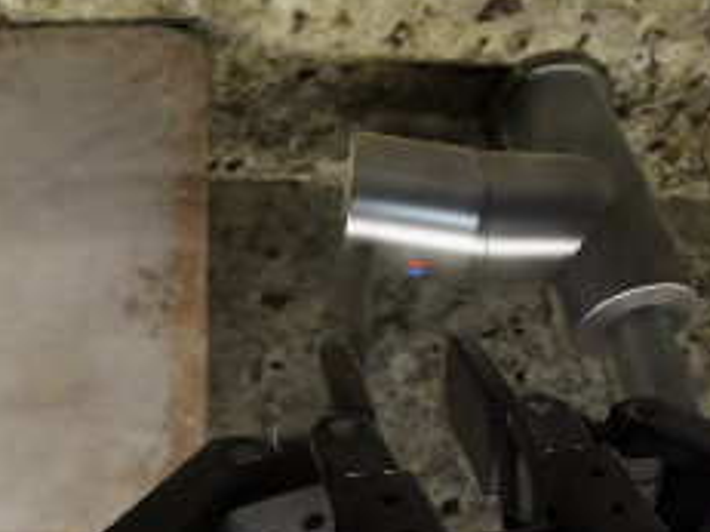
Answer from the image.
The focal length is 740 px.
Give the depth of point <548, 167> relative to the camera. No need to be exact.
=> around 9 inches
Can you tell if point <613, 275> is closer to the camera than point <398, 521>? Return a boolean.
=> false
Which is farther away in this picture, point <422, 244> or point <195, 419>?
=> point <422, 244>
Pick the nearer of point <112, 53> and point <607, 484>.
=> point <607, 484>
How long would a straight line from point <112, 53> to point <195, 419> be? No need to be exact.
=> around 5 inches
